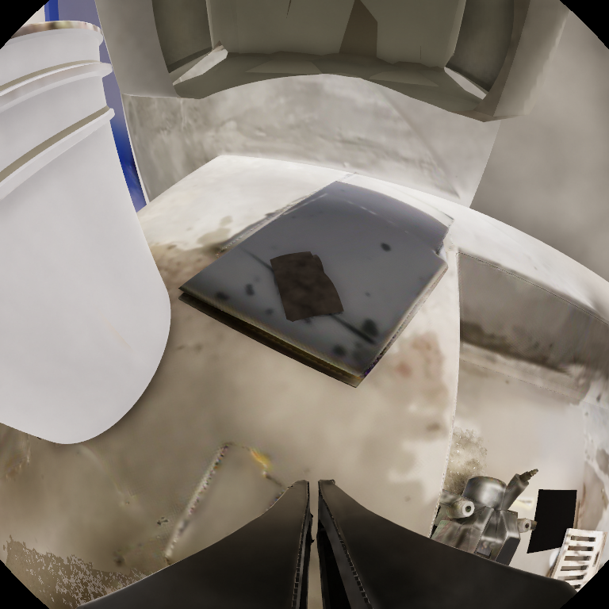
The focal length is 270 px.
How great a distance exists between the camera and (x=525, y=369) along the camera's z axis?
303mm

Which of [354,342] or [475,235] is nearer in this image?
[354,342]

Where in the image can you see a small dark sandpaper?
(304, 285)

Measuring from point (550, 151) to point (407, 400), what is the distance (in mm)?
336

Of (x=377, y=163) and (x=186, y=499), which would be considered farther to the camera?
(x=377, y=163)

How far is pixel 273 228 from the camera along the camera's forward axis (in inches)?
9.10

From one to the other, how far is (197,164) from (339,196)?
275 millimetres

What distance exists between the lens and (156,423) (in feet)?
0.41

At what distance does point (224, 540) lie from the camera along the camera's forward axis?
0.03 m

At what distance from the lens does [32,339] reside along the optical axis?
6.3cm

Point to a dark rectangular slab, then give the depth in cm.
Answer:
(354,243), 22.4 cm

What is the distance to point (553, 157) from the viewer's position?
196 mm

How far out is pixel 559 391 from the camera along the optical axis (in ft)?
0.95

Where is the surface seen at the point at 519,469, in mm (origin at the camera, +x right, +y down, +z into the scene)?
(277, 213, 229)

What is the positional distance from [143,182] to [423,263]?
0.54 meters

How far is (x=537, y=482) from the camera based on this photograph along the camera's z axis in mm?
212

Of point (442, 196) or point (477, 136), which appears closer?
point (477, 136)

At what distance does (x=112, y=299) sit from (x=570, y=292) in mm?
413

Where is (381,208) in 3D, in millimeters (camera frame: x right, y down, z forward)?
(77, -96, 255)
